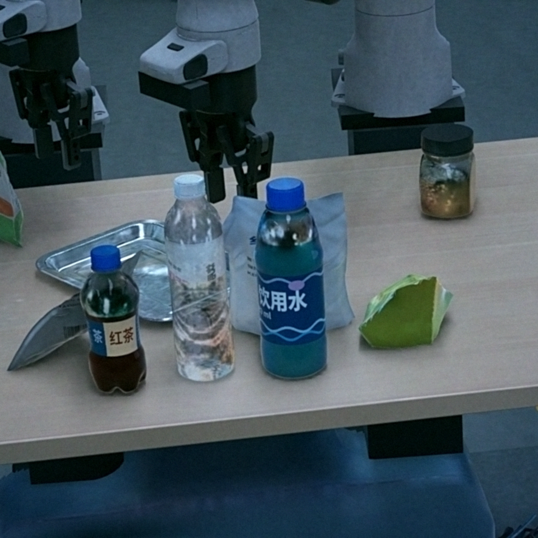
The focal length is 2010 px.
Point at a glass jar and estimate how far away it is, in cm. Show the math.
Location: (446, 184)
Edges: (447, 157), (447, 217)
Span in pixels = 217 - 157 = 60 px
Physical span ≈ 7.4 cm
Depth = focal length * physical span / span in pixels = 2010 * 7.4 / 60 = 247.9 cm
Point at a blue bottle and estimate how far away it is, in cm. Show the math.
Location: (292, 353)
Edges: (285, 211), (297, 378)
Span in pixels = sqrt((297 - 285)^2 + (378 - 211)^2) = 167 px
Physical span ≈ 18.0 cm
Depth = focal length * physical span / span in pixels = 2010 * 18.0 / 167 = 216.6 cm
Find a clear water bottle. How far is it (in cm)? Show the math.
Location: (216, 358)
Edges: (190, 198), (207, 381)
Span in pixels = sqrt((207 - 190)^2 + (381 - 198)^2) = 184 px
Physical span ≈ 19.8 cm
Depth = focal length * physical span / span in pixels = 2010 * 19.8 / 184 = 216.3 cm
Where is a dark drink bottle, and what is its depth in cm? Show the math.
Location: (123, 369)
Edges: (88, 331), (139, 326)
Span in pixels = sqrt((139 - 88)^2 + (331 - 326)^2) = 51 px
Physical span ≈ 5.2 cm
Depth = focal length * physical span / span in pixels = 2010 * 5.2 / 51 = 204.9 cm
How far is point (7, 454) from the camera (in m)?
2.004
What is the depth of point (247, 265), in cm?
213.4
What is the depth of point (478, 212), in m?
2.461
